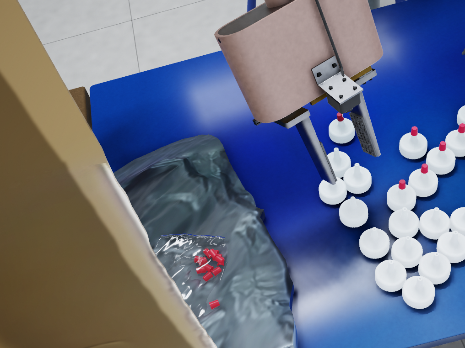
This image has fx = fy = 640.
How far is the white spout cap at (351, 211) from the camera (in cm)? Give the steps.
Physical size ≈ 3.3 cm
Edge pixels: (339, 211), (367, 211)
Size in the image = 367 − 339 = 28 px
Distance = focal length × physical size ÷ size in the image = 640 × 3.3 ÷ 28 = 75.4 cm
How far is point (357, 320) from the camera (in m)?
0.682
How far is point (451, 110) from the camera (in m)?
0.821
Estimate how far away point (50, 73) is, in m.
0.276
